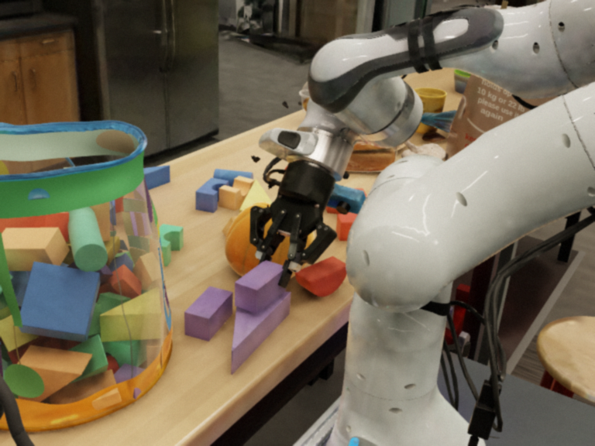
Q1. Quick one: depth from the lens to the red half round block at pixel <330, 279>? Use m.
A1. 1.07

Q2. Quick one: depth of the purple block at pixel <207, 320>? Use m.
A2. 0.94

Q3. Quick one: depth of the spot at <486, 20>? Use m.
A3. 0.80

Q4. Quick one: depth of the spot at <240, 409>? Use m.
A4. 0.87

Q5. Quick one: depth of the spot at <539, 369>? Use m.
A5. 2.63

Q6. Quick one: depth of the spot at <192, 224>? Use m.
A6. 1.27

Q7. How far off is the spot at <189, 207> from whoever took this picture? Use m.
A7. 1.33

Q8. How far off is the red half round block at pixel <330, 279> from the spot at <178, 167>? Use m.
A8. 0.58

